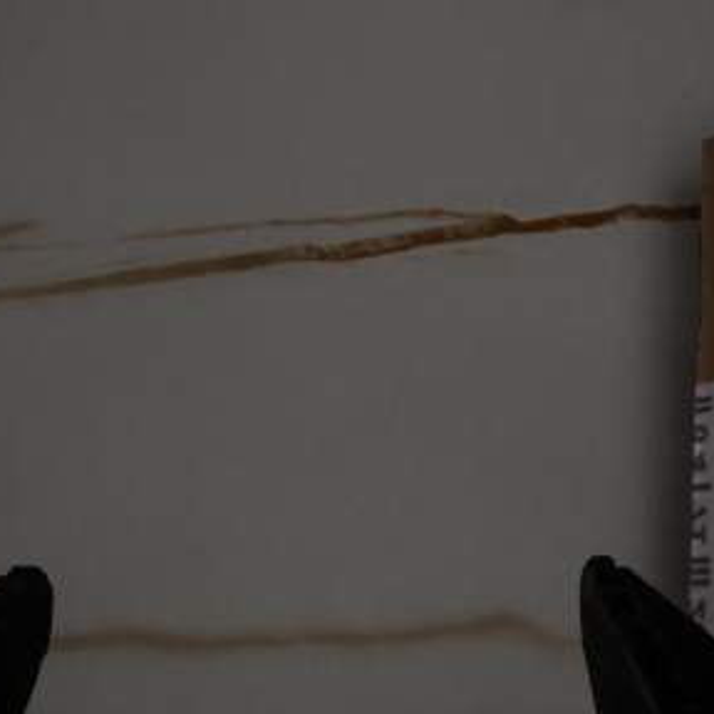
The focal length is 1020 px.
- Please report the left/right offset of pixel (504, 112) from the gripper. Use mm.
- 33 millimetres right
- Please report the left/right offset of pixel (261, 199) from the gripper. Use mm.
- 25 millimetres left
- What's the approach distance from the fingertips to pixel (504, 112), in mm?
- 179 millimetres
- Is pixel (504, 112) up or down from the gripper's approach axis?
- up
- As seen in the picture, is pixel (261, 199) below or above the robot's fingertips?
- above
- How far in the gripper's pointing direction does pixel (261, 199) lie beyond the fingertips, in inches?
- 6.1 inches
